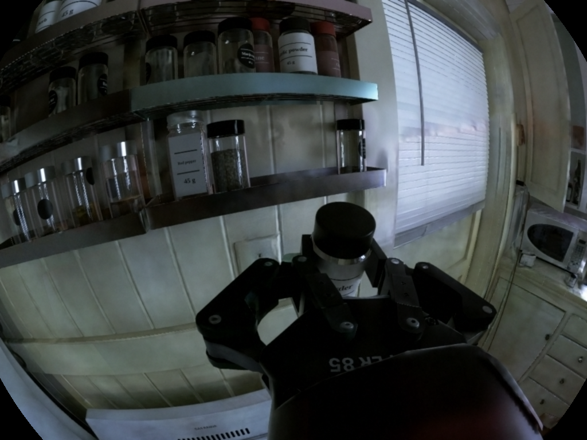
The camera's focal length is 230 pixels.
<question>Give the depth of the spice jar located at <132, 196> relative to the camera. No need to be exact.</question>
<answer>Around 8 inches.</answer>
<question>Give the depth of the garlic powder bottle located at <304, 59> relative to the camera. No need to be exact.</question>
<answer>Around 9 inches.</answer>
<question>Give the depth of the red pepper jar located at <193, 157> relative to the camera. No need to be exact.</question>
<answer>Around 8 inches.</answer>
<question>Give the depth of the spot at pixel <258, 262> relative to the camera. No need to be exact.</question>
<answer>Around 5 inches.</answer>
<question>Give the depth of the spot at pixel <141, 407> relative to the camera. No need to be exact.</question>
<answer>Around 14 inches.</answer>
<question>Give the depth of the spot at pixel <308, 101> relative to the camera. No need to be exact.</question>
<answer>Around 12 inches.</answer>
